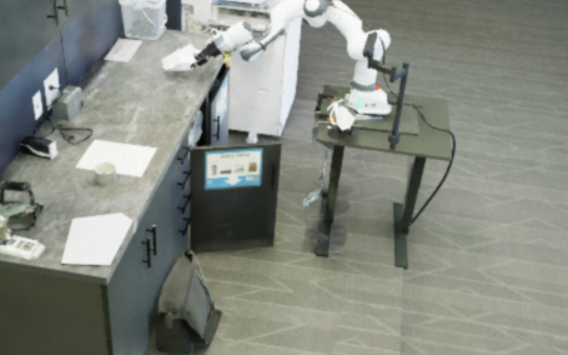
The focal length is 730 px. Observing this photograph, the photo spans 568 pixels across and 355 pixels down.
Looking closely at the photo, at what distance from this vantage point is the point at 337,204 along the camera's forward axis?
437.9 cm

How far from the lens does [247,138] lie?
15.999ft

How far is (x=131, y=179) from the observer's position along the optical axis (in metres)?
2.996

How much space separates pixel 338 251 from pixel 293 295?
17.06 inches

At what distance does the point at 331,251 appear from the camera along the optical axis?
4022 millimetres

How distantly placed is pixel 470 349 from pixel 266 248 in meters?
1.185

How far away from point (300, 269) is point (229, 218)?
18.38 inches

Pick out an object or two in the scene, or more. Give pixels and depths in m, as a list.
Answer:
- crumpled white paper [170,64]: 3.733 m
- bag [180,324]: 3.301 m
- cabinet door [221,176]: 3.667 m
- white paper sheet [96,151]: 3.139 m

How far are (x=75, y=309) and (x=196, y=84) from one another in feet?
4.749

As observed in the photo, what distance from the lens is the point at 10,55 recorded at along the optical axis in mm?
2239

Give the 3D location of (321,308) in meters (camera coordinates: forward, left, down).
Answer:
(3.667, -0.187, 0.651)

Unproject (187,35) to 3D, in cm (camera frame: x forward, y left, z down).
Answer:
(417.5, 54.9, -80.9)

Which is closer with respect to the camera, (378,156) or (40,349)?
(40,349)

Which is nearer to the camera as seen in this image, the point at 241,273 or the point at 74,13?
the point at 74,13

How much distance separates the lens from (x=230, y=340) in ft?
11.347

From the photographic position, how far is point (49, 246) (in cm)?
262.3

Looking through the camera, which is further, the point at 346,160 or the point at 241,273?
the point at 346,160

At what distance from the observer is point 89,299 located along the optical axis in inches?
103.05
